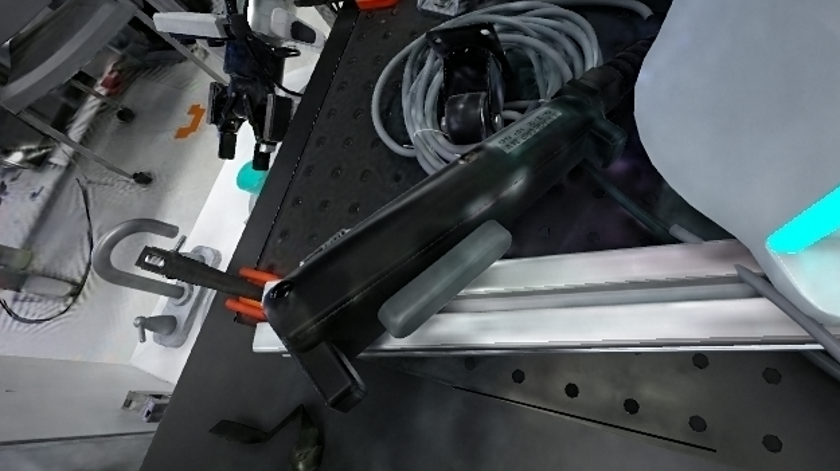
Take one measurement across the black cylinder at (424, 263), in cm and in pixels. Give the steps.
Real size ≈ 16.9 cm
Endpoints: (294, 361), (612, 123)
Apparent size = sqrt((612 - 294)^2 + (361 - 123)^2) = 397 px
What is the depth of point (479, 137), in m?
0.23
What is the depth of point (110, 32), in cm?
123.4
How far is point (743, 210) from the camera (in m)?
0.14
